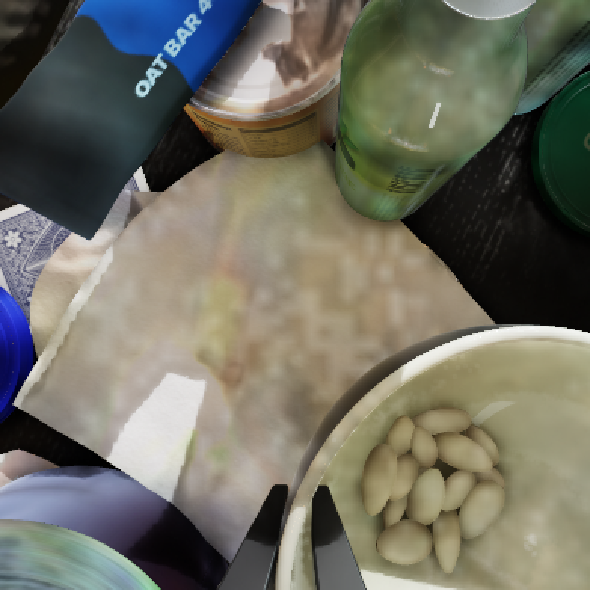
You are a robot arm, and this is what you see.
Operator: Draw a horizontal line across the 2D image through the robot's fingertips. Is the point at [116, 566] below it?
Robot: Yes.
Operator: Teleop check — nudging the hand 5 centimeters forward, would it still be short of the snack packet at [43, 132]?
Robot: Yes.
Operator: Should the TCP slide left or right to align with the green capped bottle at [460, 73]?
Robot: It's right for the green capped bottle at [460, 73].
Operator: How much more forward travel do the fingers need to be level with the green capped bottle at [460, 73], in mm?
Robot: 27 millimeters forward.
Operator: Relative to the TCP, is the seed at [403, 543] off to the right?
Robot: Yes.
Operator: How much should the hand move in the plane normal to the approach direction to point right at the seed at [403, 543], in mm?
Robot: You'd move 34 millimeters right and 39 millimeters down.
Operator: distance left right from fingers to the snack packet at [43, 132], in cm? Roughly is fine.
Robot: Probably 8 centimeters left.
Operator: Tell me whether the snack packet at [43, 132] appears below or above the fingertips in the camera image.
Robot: The snack packet at [43, 132] appears above the fingertips in the camera image.
